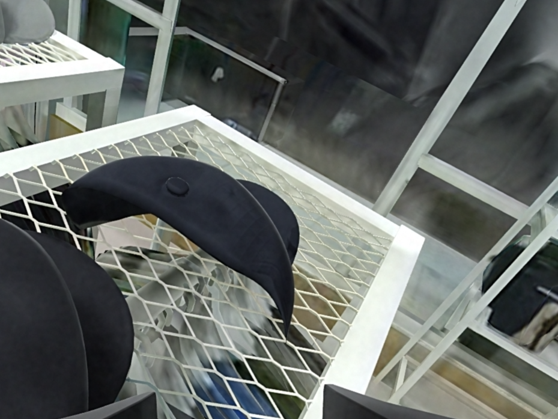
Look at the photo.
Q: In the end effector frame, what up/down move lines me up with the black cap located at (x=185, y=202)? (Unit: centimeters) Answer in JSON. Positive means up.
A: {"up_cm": 5.0}
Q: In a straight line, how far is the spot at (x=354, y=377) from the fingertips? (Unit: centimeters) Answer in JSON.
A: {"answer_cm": 23.1}
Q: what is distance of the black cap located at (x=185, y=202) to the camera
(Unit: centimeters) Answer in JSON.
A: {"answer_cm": 28.8}
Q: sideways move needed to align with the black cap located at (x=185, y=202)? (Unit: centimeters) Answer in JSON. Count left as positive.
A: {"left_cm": 4.1}
